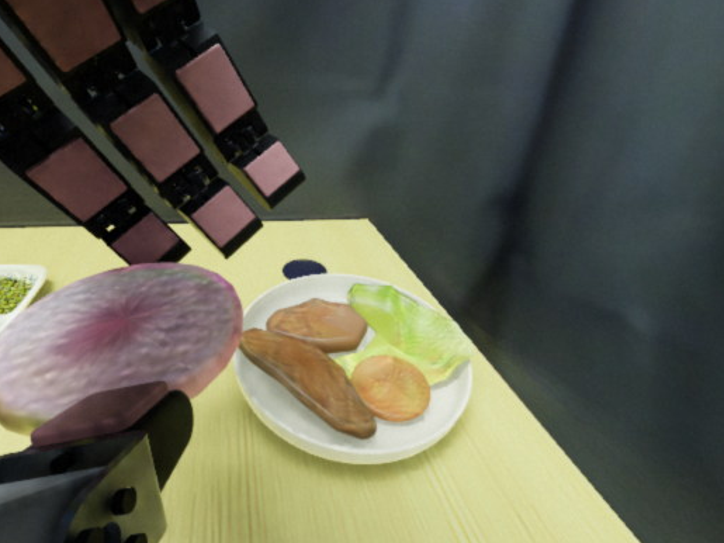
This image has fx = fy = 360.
Looking at this photo, what's the depth of the spot at <52, 58>? A rough figure will do.
0.11 meters.
In three-dimensional space, how far apart are the brown meat seen at <293, 369> and the spot at <412, 345>? A rough figure will do.
0.13 meters.
What depth would a depth sensor at the camera report for the orange round slice seen at <397, 377>? A rough figure will do.
0.32 meters.
In this picture, how far from the camera is the brown meat seen at <293, 369>? A rough figure will do.
0.29 meters.
